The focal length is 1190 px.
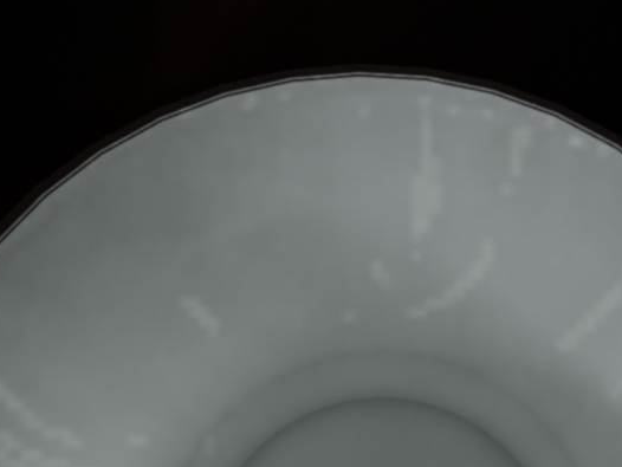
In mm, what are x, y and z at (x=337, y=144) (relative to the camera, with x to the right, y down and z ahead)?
(3, -9, 116)

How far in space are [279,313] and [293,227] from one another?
0.023 metres

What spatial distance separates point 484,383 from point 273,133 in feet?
0.220

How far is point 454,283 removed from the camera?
0.146 meters

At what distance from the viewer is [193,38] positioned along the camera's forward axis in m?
0.202

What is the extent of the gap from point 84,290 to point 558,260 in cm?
4.9

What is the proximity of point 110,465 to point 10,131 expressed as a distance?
0.073 m

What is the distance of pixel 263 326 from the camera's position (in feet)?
0.507

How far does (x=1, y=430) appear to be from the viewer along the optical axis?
0.116 metres

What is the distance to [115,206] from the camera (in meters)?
0.111

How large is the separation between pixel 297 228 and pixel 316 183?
1.1 centimetres

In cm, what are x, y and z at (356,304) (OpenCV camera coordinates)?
(0.6, 0.9, 15.5)

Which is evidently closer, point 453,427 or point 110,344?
point 110,344

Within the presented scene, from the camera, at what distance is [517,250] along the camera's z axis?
13.1 cm

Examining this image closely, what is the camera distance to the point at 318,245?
13.9 cm

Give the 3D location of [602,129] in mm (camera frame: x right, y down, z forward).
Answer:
(25, -9, 102)

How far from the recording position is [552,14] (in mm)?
199

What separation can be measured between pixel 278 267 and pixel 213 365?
2.0cm

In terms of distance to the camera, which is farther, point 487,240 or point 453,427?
point 453,427

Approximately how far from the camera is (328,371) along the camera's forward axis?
0.553 feet
